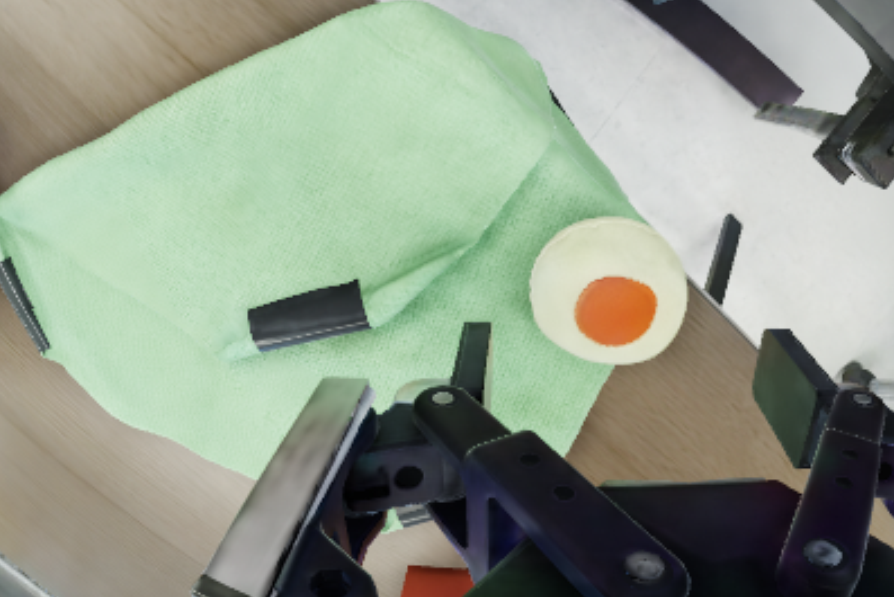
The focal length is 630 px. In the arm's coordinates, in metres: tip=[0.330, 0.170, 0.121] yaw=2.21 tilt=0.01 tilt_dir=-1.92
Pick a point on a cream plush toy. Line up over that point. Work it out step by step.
Cream plush toy: at (595, 264)
Going straight down, the gripper lands at: (612, 301)
Offset right in the picture ~ -0.006 m
Offset up in the picture ~ 0.012 m
Picture right, in the arm's axes = (cos(yaw), sin(yaw)) = (cos(2.21), sin(2.21)) = (-0.597, 0.803)
Picture up, in the arm's axes = (-sin(yaw), cos(yaw)) = (-0.803, -0.597)
Move = offset right * picture right + offset up * picture up = -0.006 * (-0.597, 0.803) + 0.012 * (-0.803, -0.597) = (-0.006, -0.012) m
Goal = tip + move = (0.330, 0.170) + (-0.006, -0.012) = (0.324, 0.158) m
Distance to move = sqrt((-0.006)**2 + (-0.012)**2) = 0.013 m
Lined up to begin with (within 0.02 m)? 0.013 < 0.02, so yes
